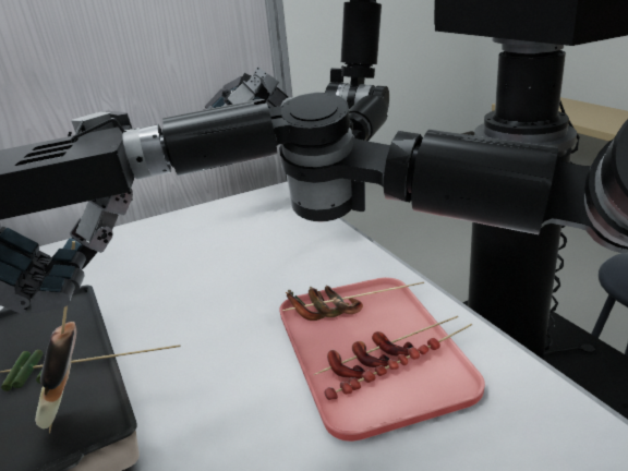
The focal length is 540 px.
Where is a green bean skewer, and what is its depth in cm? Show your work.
Pixel: (20, 376)
Edge pixels: (1, 386), (42, 353)
Span in pixels = √((42 − 1)² + (386 − 353)²) = 53 px
Real span ≈ 6.4 cm
Distance = focal length × real span / span in pixels = 540 × 6.4 / 53 = 65.2 cm
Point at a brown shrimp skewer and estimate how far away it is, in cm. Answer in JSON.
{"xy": [304, 312], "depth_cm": 83.5}
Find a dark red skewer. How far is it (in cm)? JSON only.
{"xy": [377, 338], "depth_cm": 75.5}
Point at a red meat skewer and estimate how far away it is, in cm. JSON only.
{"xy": [433, 342], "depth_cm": 73.9}
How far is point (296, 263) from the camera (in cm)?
100.6
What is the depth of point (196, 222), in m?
1.200
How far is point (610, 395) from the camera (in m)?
1.116
